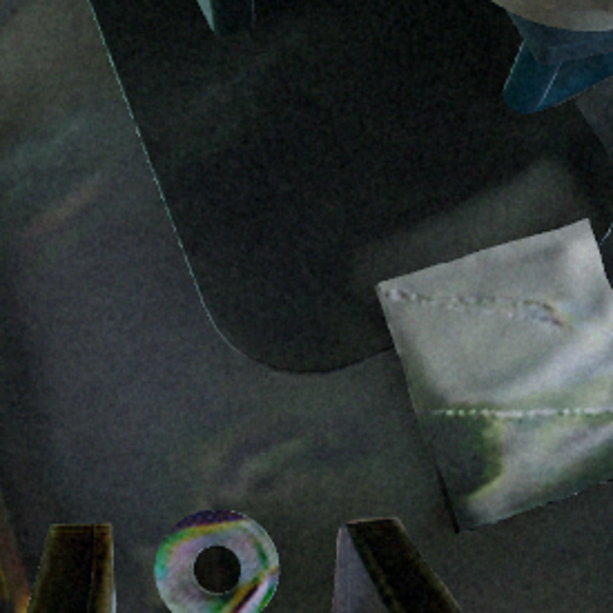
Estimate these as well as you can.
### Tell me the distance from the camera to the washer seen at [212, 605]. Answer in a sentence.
It's 10 centimetres away.

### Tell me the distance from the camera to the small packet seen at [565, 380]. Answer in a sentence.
It's 11 centimetres away.

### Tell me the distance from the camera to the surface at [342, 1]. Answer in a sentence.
It's 14 centimetres away.

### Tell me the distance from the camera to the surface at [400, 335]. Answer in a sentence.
It's 11 centimetres away.

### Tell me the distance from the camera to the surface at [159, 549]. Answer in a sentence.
It's 10 centimetres away.

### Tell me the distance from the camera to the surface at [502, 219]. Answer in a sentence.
It's 12 centimetres away.

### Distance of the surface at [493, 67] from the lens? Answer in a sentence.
That's 13 centimetres.

